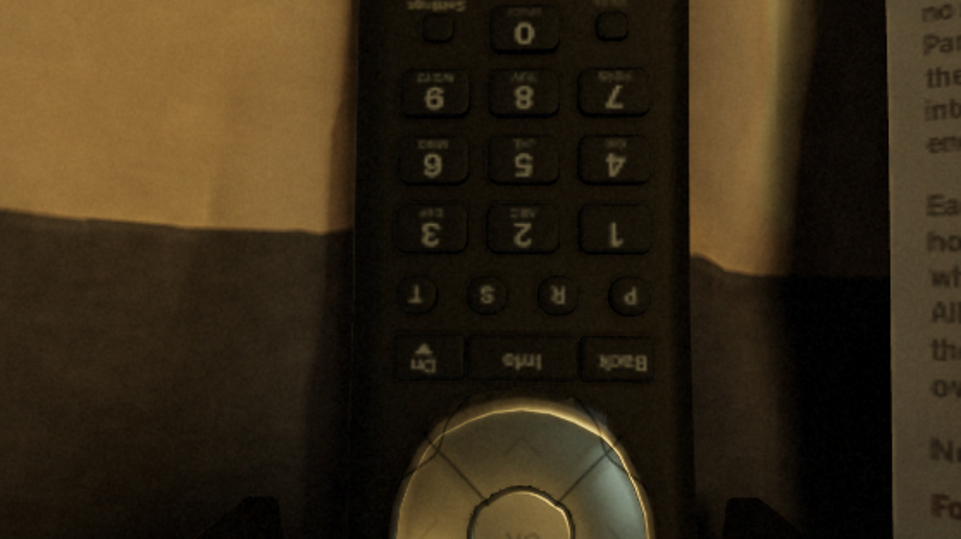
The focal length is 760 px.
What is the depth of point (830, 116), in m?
0.13
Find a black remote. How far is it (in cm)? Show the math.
Position in the image: (541, 348)
Opposite edges: (353, 249), (690, 249)
Size in pixels = 690 - 353 = 337 px
Actual size ~ 4.7 cm
Distance = focal length * actual size / size in pixels = 760 * 4.7 / 337 = 10.6 cm
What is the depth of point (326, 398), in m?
0.12
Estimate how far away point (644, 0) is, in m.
0.11
